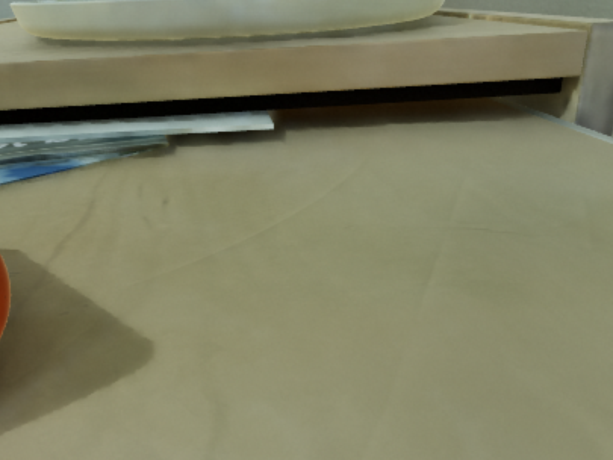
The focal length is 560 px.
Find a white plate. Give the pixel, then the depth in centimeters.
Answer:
(114,20), 23.8 centimeters

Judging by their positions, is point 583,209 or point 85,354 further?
point 583,209

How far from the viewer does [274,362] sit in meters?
0.09

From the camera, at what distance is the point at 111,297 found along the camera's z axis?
11.1cm

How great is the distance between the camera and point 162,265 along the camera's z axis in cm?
12.5

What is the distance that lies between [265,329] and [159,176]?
9.8 centimetres

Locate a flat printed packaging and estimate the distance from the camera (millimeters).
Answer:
[235,121], 223 millimeters

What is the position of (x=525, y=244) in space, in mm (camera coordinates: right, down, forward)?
(49, 3, 139)

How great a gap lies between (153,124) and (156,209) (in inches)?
2.98

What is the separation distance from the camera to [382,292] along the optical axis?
4.59 inches

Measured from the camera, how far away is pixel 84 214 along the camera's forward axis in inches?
5.99

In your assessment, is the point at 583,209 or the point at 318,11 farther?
the point at 318,11

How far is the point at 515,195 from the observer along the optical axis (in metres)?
0.17

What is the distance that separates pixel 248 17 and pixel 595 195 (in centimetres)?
14.8

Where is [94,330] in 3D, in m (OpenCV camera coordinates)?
(-0.039, 0.018, 0.100)

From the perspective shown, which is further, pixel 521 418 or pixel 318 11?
pixel 318 11

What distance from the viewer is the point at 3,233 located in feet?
0.46

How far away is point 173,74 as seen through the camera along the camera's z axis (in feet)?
0.71

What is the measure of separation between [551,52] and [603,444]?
199 millimetres
